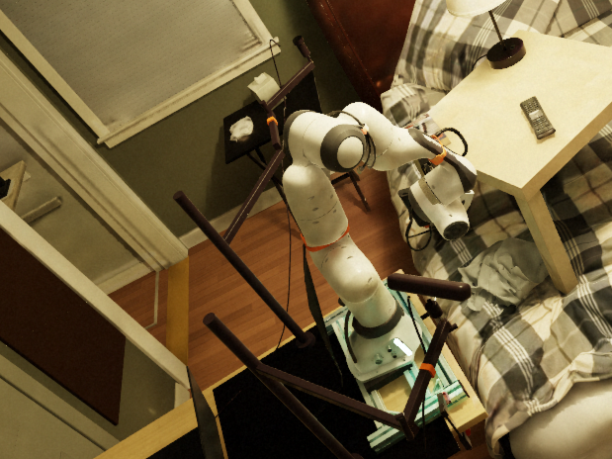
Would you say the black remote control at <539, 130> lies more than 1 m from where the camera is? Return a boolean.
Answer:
True
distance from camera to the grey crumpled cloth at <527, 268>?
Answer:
2.29 m.
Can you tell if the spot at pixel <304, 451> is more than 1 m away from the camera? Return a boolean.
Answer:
True
